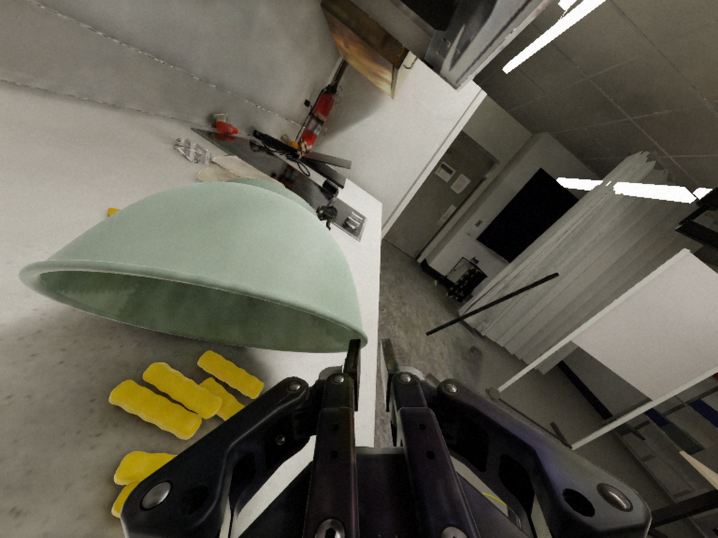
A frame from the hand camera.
- How far away does the green bowl at pixel x=226, y=237 sit from the point where this was shot?
A. 0.235 meters
B. 0.090 meters
C. 0.380 meters
D. 0.146 meters
- B
- How far away does the extinguisher at pixel x=325, y=103 sit from the point where this was shot?
A. 1.180 meters
B. 3.547 meters
C. 0.681 meters
D. 2.046 meters
- A
- How far away does the surface at x=7, y=372 sit from the point where this was shot?
A. 0.074 meters
B. 0.128 meters
- B
- How far away does the surface at x=79, y=417 sit from the point where this was shot?
A. 0.199 meters
B. 0.130 meters
C. 0.056 meters
D. 0.085 meters
- B
- How far away does the surface at x=161, y=98 sit from the point where this was shot?
A. 1.095 meters
B. 0.526 meters
- B
- How far away does the surface at x=381, y=166 sit from the point where this was shot?
A. 2.343 meters
B. 1.577 meters
- B
- Less than 0.19 meters between the lens and the surface at x=70, y=70?
A. Yes
B. No
- B
- What's the depth to the surface at x=71, y=375?
A. 0.141 meters
B. 0.070 meters
C. 0.034 meters
- A
